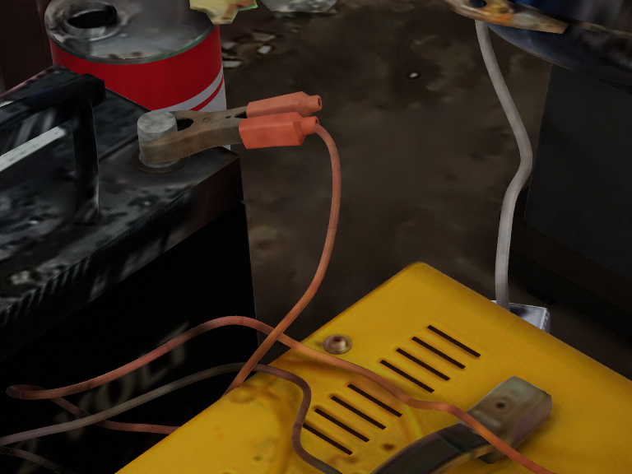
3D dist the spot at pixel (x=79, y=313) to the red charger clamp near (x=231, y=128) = 120 millimeters.
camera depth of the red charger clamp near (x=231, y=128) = 965 millimeters.
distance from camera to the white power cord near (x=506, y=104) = 1161 millimeters.
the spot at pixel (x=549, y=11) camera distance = 1071 millimeters.
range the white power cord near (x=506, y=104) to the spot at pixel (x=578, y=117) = 45 millimeters.
